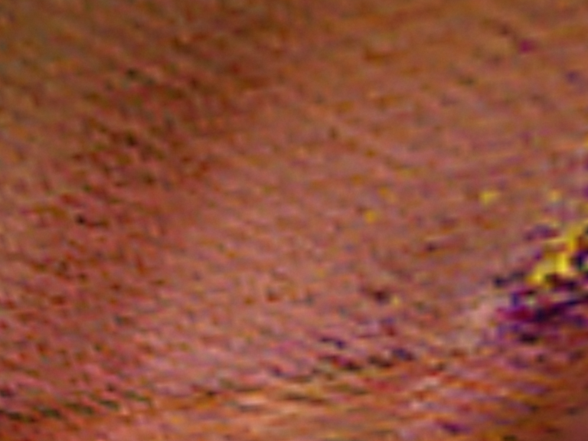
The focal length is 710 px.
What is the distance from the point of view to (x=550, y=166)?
107 millimetres

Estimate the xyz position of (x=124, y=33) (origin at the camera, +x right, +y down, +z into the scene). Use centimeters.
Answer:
(-2.5, -2.7, 10.4)

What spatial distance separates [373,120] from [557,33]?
0.093ft

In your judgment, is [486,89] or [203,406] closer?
[486,89]

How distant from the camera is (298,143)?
0.108 meters

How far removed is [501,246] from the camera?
0.113 m

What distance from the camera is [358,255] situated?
11.5 centimetres

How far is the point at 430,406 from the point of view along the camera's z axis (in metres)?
0.126

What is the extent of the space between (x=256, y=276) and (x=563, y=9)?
6.2 centimetres

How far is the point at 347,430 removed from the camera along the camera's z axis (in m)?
0.130

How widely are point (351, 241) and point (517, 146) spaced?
0.030 m

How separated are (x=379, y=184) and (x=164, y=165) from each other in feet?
0.111

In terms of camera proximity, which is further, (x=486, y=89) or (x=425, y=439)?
(x=425, y=439)

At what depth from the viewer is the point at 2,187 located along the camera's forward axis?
0.378 ft

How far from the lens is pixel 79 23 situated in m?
0.103

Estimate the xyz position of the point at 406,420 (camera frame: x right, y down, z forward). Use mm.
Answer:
(20, 36, 128)

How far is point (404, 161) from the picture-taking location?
0.355 ft

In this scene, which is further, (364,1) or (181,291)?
(181,291)

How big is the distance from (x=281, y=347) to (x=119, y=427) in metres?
0.036

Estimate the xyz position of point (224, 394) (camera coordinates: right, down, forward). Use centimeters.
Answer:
(-1.3, 3.2, 12.9)

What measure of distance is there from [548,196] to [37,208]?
81 millimetres
